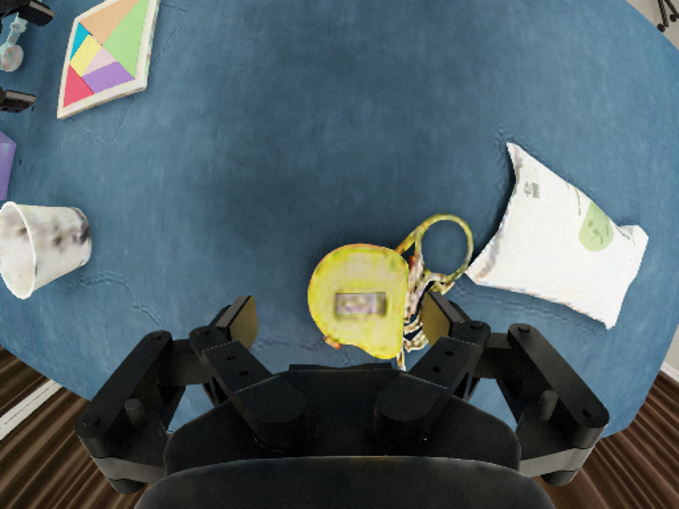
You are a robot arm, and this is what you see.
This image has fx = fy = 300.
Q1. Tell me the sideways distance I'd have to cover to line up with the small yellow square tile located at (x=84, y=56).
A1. I'd say 24.4 cm left.

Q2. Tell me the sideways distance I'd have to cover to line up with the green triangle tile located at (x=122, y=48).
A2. I'd say 18.9 cm left.

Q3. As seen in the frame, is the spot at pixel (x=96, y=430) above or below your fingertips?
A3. The spot at pixel (x=96, y=430) appears below the fingertips in the frame.

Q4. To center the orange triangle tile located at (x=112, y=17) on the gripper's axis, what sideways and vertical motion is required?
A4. Aligning the claw with the orange triangle tile located at (x=112, y=17) in the gripper's own frame takes 21.3 cm left and 24.0 cm up.

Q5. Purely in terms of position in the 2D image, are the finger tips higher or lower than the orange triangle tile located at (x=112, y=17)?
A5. The finger tips are lower in the 2D image.

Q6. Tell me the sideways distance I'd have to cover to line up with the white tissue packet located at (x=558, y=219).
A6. I'd say 16.2 cm right.

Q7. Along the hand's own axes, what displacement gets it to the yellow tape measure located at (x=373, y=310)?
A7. Move 2.2 cm right, 1.9 cm down and 3.7 cm forward.

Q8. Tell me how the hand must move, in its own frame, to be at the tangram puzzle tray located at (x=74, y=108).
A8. In the end effector's frame, the offset from the fingertips to the tangram puzzle tray located at (x=74, y=108) is 24.7 cm left, 15.3 cm up and 6.7 cm forward.

